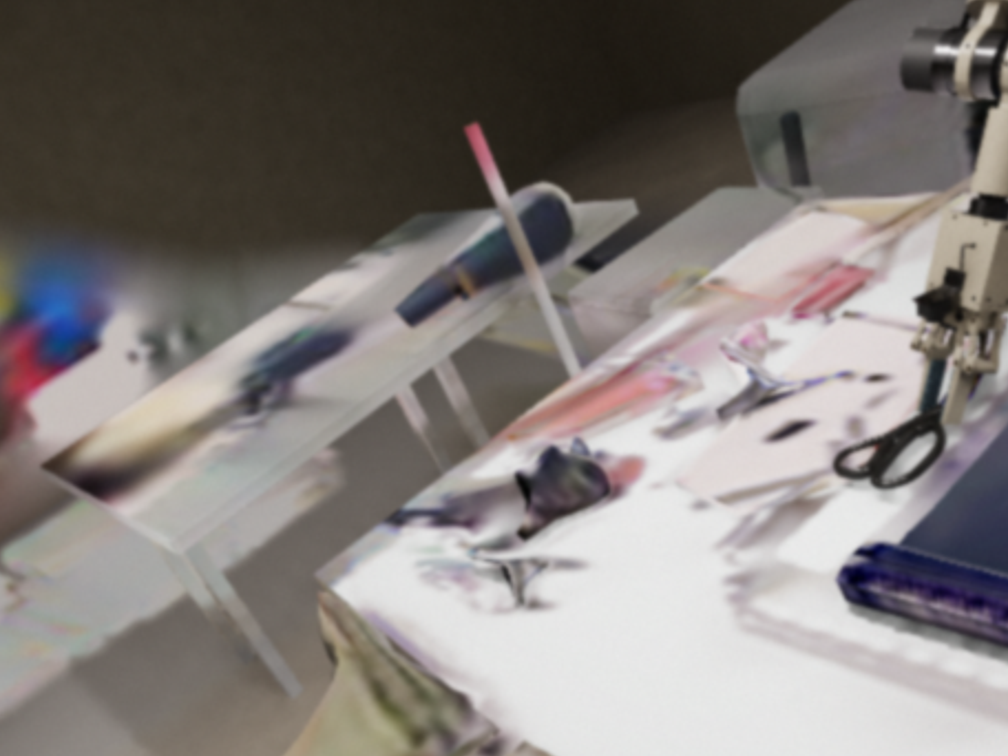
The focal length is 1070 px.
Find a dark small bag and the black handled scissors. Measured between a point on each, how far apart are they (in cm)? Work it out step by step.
Dark small bag: at (558, 496), depth: about 122.4 cm
Black handled scissors: at (903, 434), depth: about 107.9 cm
Difference across the image: about 34.9 cm
Depth difference = 122.4 - 107.9 = 14.5 cm
Distance = sqrt(difference across the image^2 + depth difference^2) = sqrt(34.9^2 + 14.5^2) = 37.8 cm
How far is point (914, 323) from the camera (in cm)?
125.3
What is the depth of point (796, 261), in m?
1.525
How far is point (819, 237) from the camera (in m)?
1.562
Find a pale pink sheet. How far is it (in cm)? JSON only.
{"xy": [761, 469], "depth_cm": 113.7}
